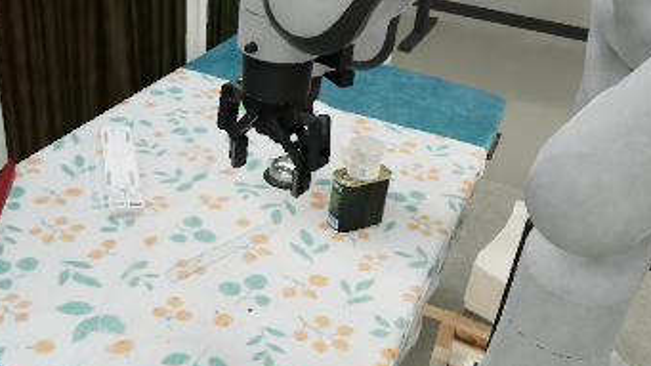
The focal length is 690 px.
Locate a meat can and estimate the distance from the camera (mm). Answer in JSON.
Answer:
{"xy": [352, 210], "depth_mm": 1080}

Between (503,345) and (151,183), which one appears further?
(151,183)

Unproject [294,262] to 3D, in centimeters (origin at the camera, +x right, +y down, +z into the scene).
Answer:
(-4.6, 11.6, 102.7)

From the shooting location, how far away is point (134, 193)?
1112 mm

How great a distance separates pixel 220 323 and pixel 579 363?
0.431 m

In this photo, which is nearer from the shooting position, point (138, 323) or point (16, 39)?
point (138, 323)

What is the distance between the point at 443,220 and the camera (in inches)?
46.14

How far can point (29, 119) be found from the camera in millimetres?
1857

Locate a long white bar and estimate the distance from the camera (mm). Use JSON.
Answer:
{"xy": [125, 174], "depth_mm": 1148}

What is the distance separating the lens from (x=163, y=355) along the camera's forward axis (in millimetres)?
838

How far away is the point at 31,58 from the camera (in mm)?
1765

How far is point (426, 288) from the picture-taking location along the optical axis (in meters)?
1.026

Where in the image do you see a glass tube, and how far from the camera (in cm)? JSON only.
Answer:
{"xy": [262, 231], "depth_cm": 105.1}

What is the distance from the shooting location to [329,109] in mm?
1491

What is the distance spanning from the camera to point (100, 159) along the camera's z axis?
3.959ft

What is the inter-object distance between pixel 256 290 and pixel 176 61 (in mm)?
1032

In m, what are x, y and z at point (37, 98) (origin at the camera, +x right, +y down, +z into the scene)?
(-0.784, -0.231, 1.827)

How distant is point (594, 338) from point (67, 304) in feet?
2.058

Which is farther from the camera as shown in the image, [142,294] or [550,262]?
[142,294]

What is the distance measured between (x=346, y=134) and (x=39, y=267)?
2.198ft
